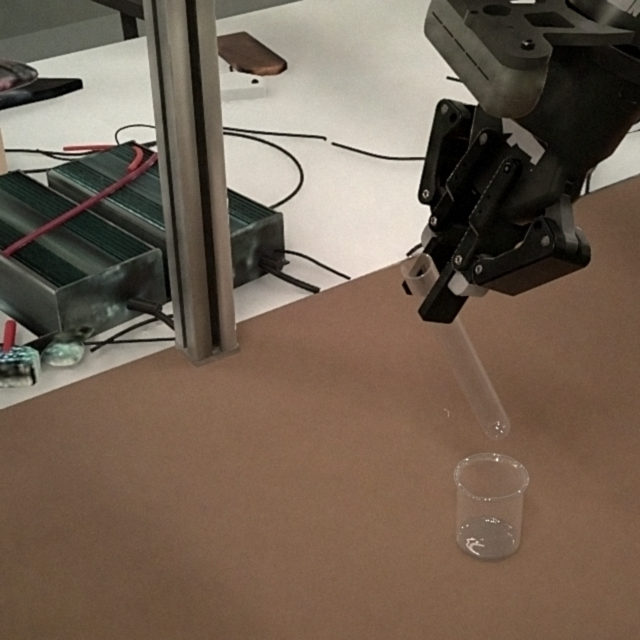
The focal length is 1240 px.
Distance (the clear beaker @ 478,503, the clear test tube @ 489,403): 87 mm
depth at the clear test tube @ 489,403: 761 mm
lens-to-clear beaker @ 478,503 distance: 815 mm
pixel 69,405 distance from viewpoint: 1013 mm
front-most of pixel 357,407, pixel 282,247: Pixel 357,407
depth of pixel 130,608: 814 mm
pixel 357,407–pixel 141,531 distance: 213 mm
